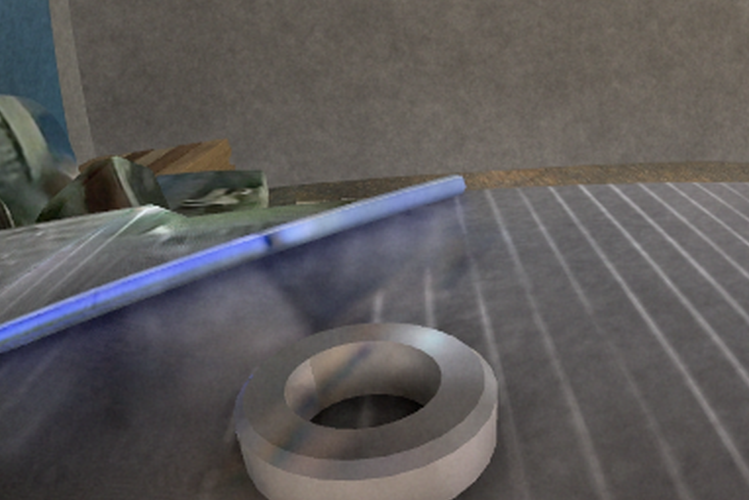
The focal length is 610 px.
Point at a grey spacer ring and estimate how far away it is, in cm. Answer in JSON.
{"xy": [363, 465], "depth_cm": 8.2}
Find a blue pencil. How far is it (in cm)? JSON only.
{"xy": [0, 336], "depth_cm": 14.4}
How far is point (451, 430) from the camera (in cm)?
8.6
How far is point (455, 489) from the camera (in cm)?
8.9
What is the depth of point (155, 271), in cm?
16.7
